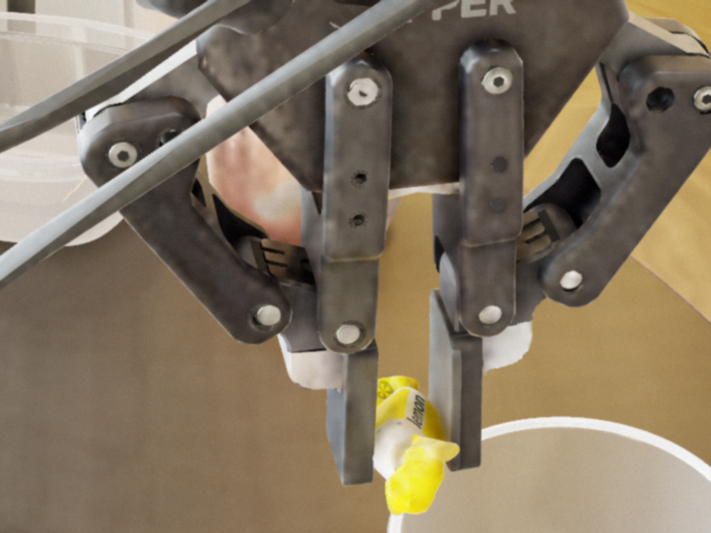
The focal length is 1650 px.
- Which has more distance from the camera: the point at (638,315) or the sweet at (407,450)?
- The point at (638,315).
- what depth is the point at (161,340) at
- ~73.5 cm.
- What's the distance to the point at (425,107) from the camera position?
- ~31.6 cm.
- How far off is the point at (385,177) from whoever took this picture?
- ~31.5 cm.
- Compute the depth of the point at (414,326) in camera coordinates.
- ~74.9 cm.
